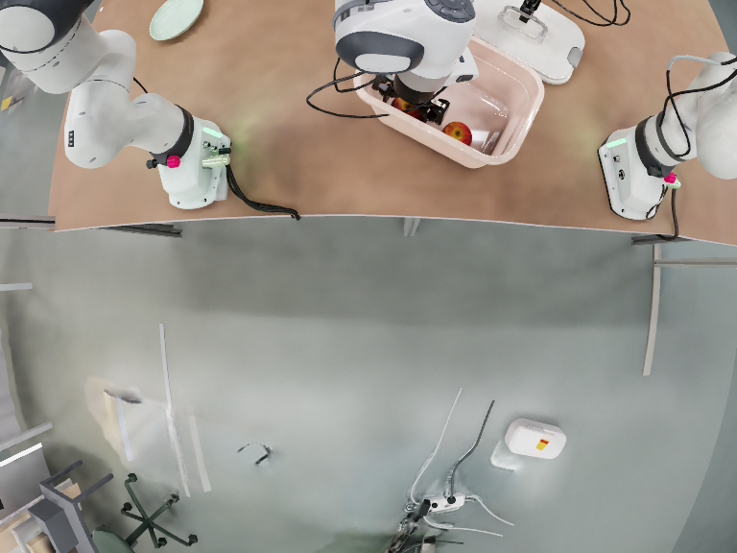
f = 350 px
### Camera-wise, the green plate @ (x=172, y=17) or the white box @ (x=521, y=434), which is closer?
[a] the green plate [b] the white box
a

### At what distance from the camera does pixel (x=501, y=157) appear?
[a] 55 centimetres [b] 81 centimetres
a

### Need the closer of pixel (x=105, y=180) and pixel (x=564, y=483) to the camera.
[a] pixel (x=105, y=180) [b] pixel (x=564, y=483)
a

